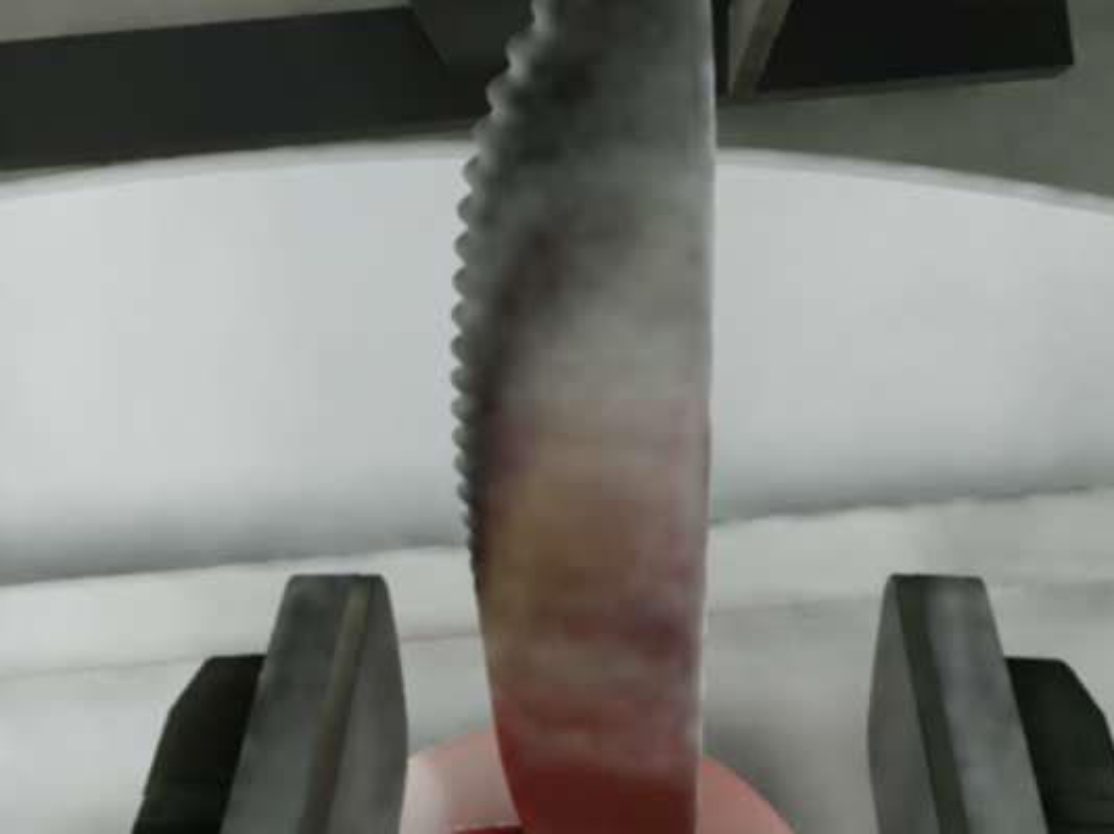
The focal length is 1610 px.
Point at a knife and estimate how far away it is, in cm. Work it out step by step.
Location: (565, 417)
Edge pixels: (451, 413), (712, 417)
Apparent size = √((712 − 451)² + (417 − 413)²) = 261 px
Physical size ≈ 1.7 cm
Distance = focal length × physical size ÷ apparent size = 1610 × 1.7 ÷ 261 = 10.5 cm
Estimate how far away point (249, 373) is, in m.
0.235
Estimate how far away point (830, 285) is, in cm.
23.7
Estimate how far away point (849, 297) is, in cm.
23.7
